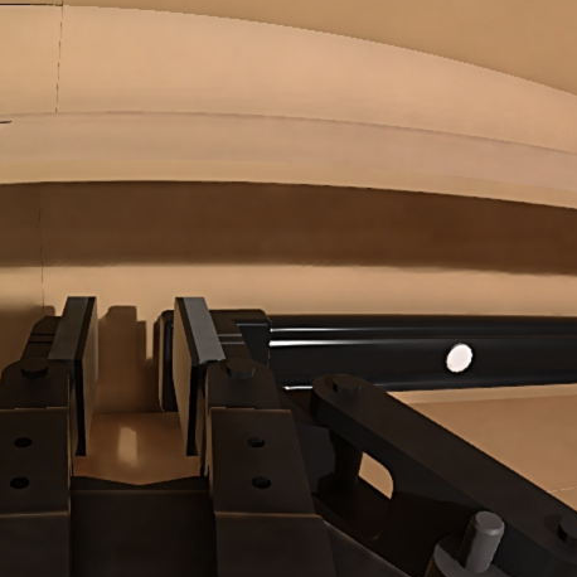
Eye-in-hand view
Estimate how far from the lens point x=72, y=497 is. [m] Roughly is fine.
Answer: 0.08 m
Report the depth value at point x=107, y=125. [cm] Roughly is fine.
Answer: 11 cm
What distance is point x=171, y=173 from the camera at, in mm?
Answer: 79 mm
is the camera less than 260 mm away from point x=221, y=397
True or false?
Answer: true
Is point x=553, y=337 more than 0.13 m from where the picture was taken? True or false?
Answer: true
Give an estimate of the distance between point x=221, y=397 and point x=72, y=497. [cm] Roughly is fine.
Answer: 3 cm
